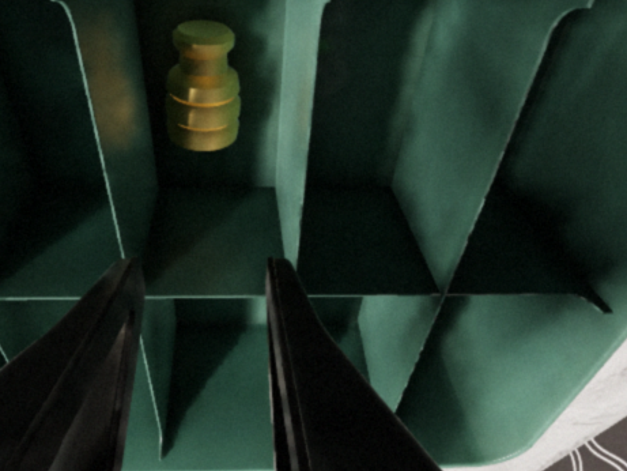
1. Out of the gold coloured ridged cylinder at (x=200, y=104) and the surface at (x=362, y=143), which is closer in?
The gold coloured ridged cylinder at (x=200, y=104), by the look of it.
2. Out of the surface at (x=274, y=267) and the surface at (x=246, y=169), which is closer in?
The surface at (x=274, y=267), by the look of it.
3. Out of the surface at (x=392, y=44) and the surface at (x=423, y=414), which is closer in?
The surface at (x=392, y=44), by the look of it.
4. Out of the surface at (x=197, y=422) and the surface at (x=491, y=60), which is closer in?
The surface at (x=491, y=60), by the look of it.
5. How distant is the surface at (x=197, y=422) from the gold coloured ridged cylinder at (x=200, y=104)? Measure in cm.
About 17.5 centimeters, straight-line.
6. Give the 3D distance separating the surface at (x=246, y=169) and the surface at (x=491, y=60). Measure in cm.
~11.3 centimeters
